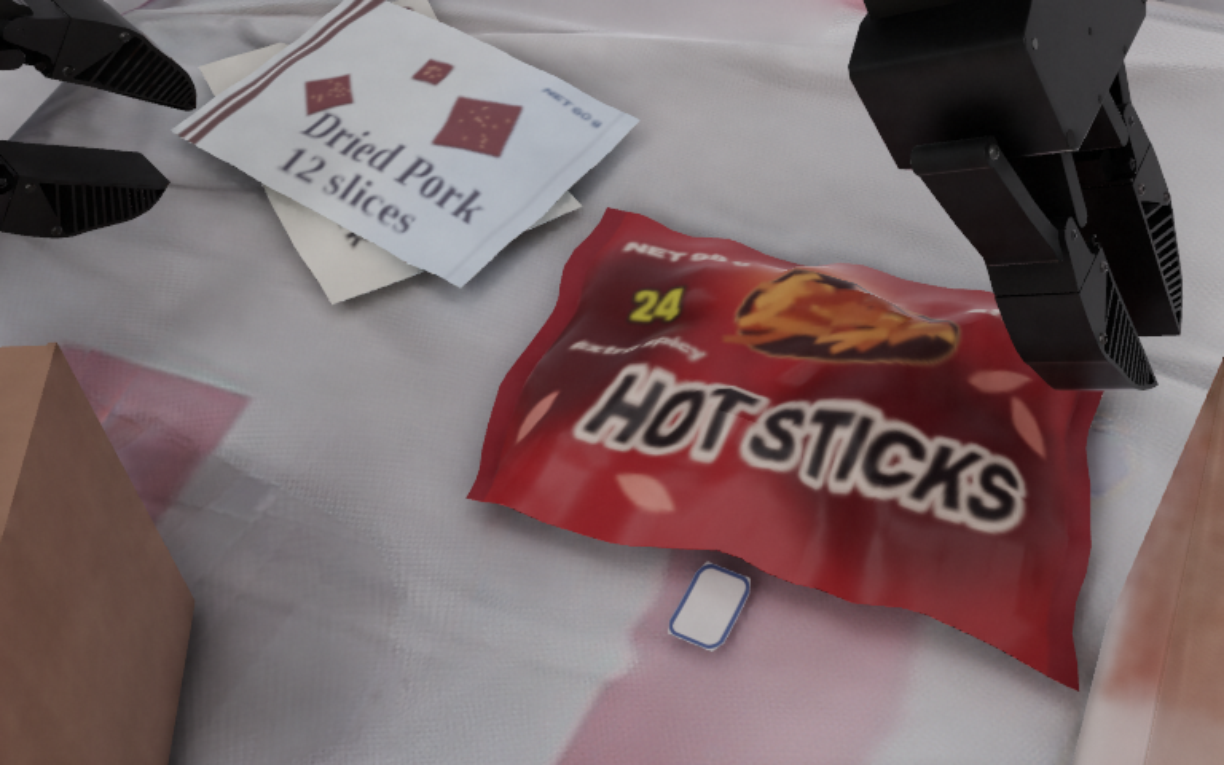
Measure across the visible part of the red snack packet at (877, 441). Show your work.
True size ≈ 21.0 cm
Opposite edges: (536, 334), (1089, 508)
Size in the image = sqrt((1089 - 536)^2 + (508 - 334)^2) = 580 px
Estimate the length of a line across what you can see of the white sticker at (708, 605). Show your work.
True size ≈ 2.0 cm
Opposite edges: (685, 594), (737, 619)
Size in the image = sqrt((737 - 685)^2 + (619 - 594)^2) = 58 px
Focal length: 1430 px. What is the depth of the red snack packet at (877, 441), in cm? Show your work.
Depth = focal length * true size / size in the image = 1430 * 21.0 / 580 = 51.8 cm
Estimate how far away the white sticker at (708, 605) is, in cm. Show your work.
Depth = focal length * true size / size in the image = 1430 * 2.0 / 58 = 49.3 cm
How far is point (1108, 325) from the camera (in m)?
0.439
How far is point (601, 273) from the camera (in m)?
0.556
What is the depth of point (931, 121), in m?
0.399
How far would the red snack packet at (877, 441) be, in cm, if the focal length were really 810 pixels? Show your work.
Depth = focal length * true size / size in the image = 810 * 21.0 / 580 = 29.3 cm
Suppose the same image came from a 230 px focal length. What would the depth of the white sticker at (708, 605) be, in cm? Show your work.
Depth = focal length * true size / size in the image = 230 * 2.0 / 58 = 7.9 cm
